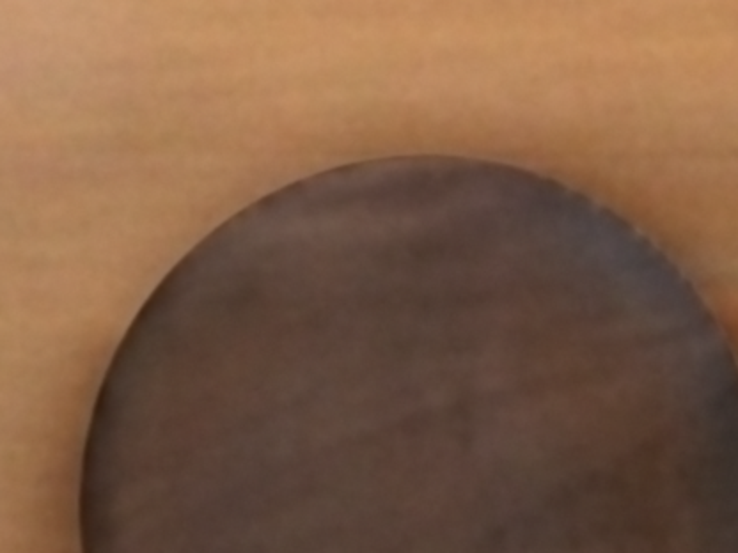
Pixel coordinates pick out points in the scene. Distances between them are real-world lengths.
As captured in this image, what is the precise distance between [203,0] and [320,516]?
0.048m

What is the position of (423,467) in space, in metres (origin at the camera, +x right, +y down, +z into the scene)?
(0.002, 0.008, 0.062)

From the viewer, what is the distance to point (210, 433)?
0.064 meters

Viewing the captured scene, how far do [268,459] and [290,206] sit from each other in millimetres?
11

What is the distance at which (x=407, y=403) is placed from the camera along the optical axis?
0.063 metres

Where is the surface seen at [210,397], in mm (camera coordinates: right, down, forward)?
(-6, 5, 64)

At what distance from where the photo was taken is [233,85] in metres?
0.099

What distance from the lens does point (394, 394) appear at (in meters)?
0.063

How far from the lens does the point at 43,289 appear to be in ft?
0.319

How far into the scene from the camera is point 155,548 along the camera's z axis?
0.063 m

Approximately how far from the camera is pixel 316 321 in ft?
0.210

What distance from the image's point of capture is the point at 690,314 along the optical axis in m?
0.063

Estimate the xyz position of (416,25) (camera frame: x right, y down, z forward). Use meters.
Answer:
(0.003, -0.016, 0.099)

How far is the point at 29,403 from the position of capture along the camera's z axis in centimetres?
9.6
